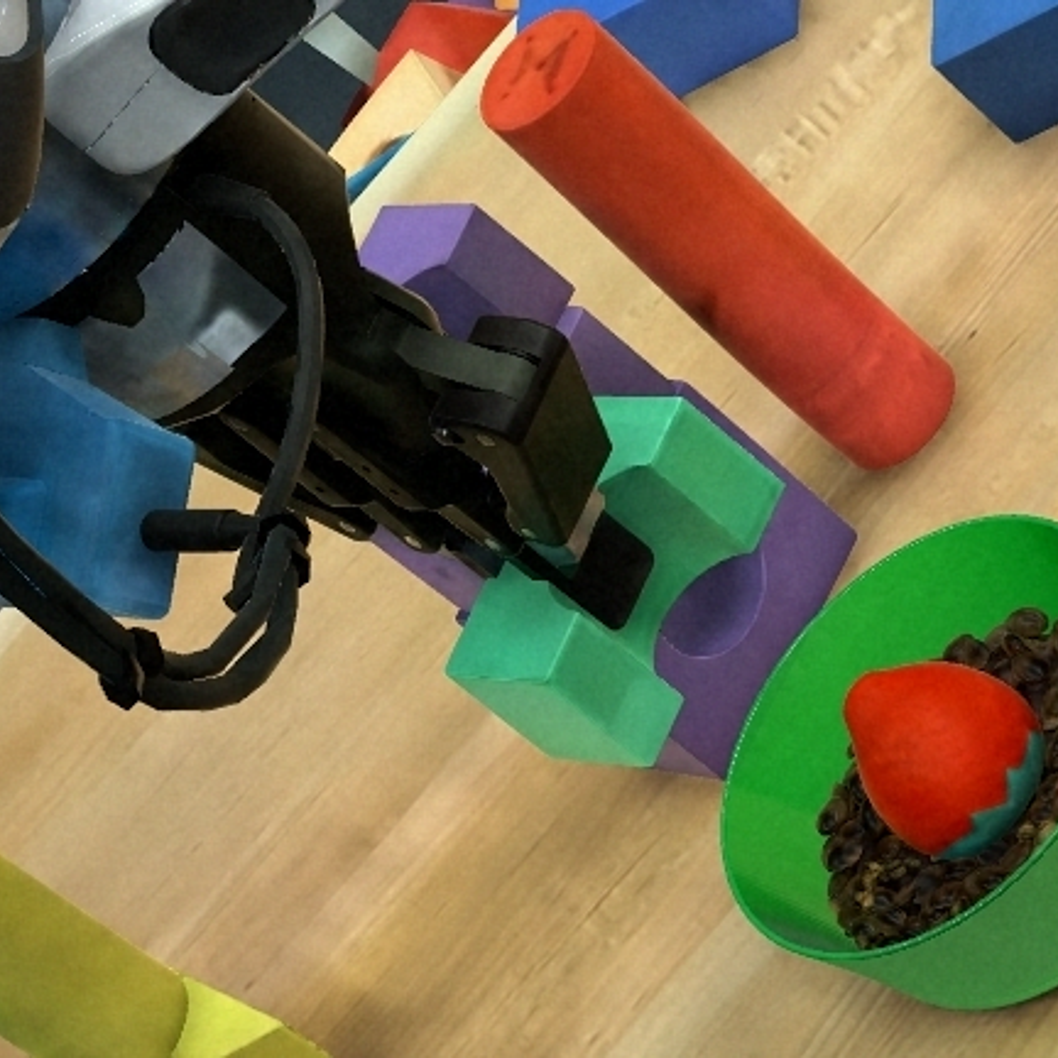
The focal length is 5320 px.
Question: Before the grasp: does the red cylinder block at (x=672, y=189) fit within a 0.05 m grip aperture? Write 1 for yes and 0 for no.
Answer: 1

